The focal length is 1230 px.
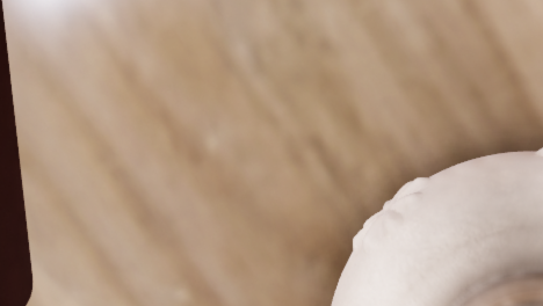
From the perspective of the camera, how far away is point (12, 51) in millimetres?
163

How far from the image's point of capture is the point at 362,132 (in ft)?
0.527

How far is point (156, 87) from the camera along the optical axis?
16.2 centimetres

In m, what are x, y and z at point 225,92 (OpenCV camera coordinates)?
(-0.006, -0.008, 0.162)

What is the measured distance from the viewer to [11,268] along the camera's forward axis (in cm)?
7.7

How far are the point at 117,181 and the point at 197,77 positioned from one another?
0.018 m

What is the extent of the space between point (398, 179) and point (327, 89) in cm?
1.5

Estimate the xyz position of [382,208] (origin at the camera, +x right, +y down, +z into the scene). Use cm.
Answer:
(1.5, 0.7, 16.2)

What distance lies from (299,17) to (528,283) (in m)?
0.045

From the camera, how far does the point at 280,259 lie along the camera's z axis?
165mm

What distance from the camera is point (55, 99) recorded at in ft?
0.538

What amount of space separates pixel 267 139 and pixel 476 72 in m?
0.029

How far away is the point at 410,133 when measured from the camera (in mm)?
160

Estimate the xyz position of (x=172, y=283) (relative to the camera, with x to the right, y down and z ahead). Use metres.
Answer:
(-0.013, 0.018, 0.167)

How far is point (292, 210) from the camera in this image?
164 mm

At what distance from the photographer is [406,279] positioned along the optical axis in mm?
146

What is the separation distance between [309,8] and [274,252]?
0.107ft
